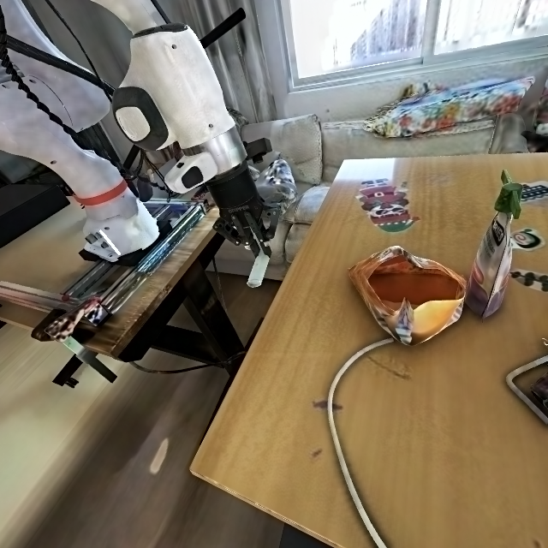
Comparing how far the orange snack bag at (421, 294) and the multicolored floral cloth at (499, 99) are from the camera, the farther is the multicolored floral cloth.
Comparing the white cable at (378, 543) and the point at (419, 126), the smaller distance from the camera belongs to the white cable at (378, 543).
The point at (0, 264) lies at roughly 94.0 cm from the camera.
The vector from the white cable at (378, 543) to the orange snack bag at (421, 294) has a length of 22.7 cm.
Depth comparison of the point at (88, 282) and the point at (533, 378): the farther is the point at (88, 282).
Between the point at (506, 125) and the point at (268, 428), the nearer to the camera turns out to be the point at (268, 428).
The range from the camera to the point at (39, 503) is 115.1 cm.
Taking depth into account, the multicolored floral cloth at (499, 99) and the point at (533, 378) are 153.3 cm apart.
